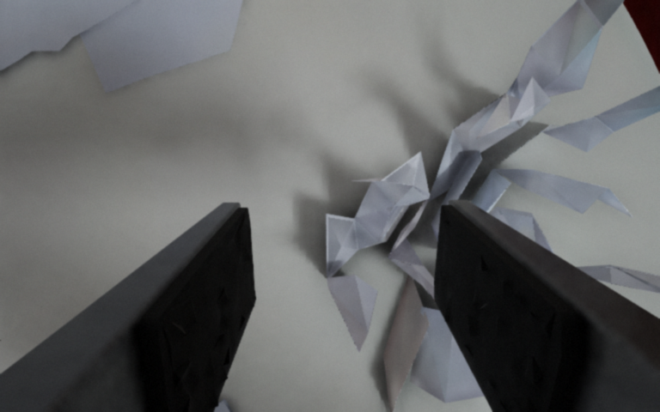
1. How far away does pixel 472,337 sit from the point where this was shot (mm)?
62 mm.
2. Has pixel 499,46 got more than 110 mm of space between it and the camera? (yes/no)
Yes.
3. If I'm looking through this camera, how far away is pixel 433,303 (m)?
0.19 m.
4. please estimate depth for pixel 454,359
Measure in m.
0.16 m.
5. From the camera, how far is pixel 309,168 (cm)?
19 cm.
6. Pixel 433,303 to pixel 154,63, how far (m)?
0.20 m.
